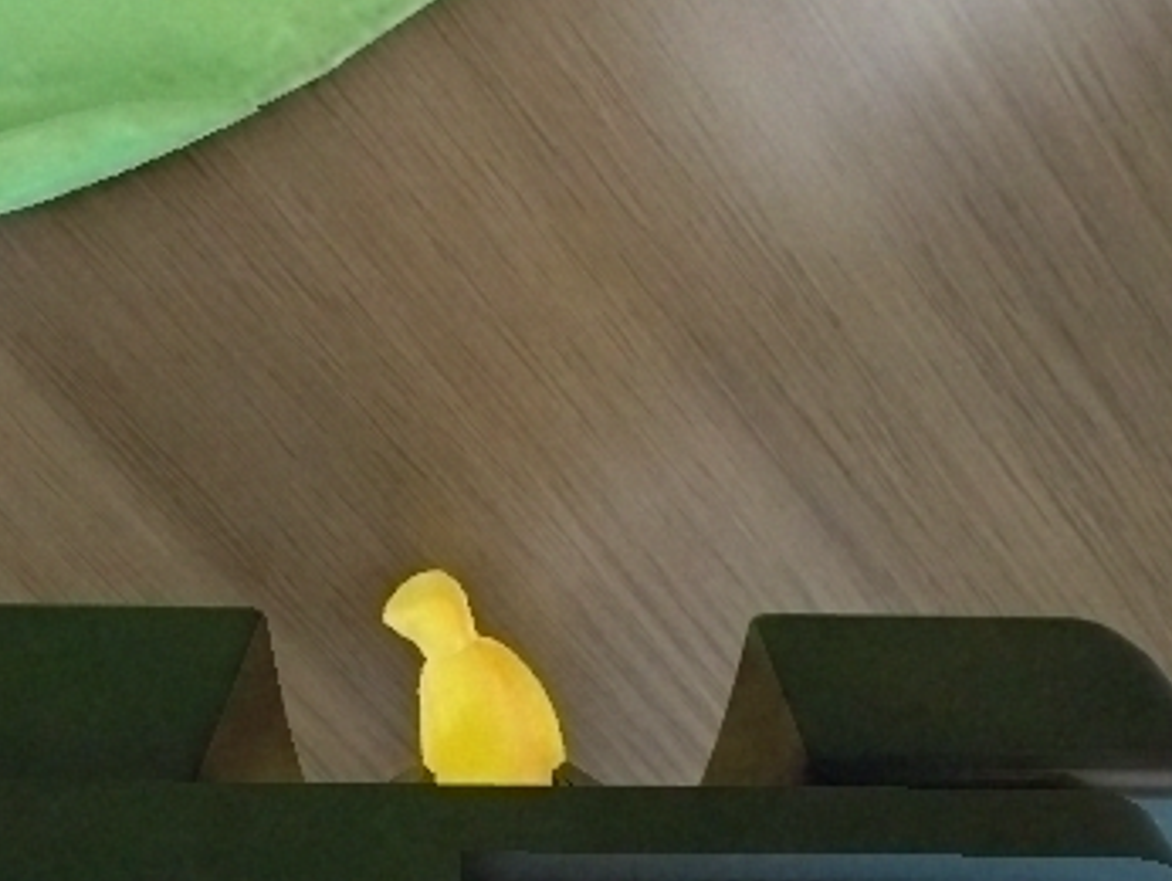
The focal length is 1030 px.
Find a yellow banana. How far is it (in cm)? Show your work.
Position in the image: (492, 706)
Edge pixels: (420, 697), (528, 667)
Size in the image = sqrt((528 - 420)^2 + (697 - 667)^2) = 112 px
Actual size: about 1.5 cm
Distance = focal length * actual size / size in the image = 1030 * 1.5 / 112 = 13.8 cm
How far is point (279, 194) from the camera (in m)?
0.141
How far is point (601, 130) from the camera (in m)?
0.138
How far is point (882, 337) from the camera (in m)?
0.146
